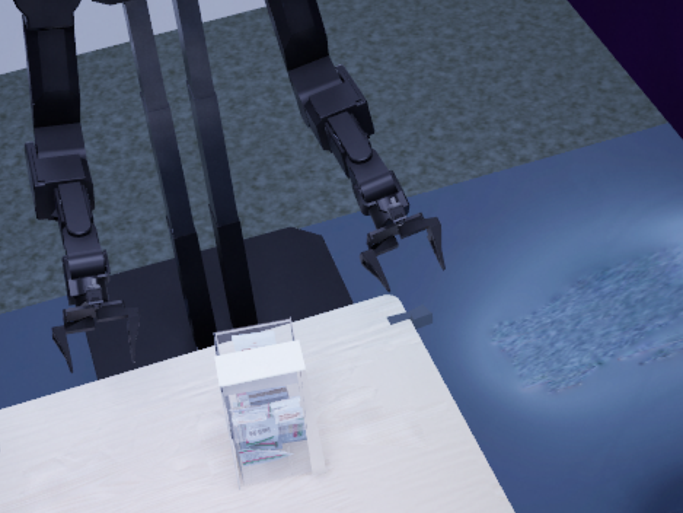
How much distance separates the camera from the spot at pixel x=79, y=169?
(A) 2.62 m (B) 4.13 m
A
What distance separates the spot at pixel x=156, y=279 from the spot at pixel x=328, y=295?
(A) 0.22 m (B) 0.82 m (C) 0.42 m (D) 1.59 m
C
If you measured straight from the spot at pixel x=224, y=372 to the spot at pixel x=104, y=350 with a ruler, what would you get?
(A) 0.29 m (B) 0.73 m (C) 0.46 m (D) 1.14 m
D
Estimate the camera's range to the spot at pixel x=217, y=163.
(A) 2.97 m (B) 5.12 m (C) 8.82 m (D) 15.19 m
A
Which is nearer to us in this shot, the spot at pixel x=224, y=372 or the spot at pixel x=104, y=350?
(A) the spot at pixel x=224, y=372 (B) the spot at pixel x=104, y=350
A
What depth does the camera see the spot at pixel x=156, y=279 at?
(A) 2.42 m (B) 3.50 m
B
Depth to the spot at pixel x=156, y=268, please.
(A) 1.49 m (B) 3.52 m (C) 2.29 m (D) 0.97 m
B
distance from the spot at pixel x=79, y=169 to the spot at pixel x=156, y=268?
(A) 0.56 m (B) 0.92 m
B
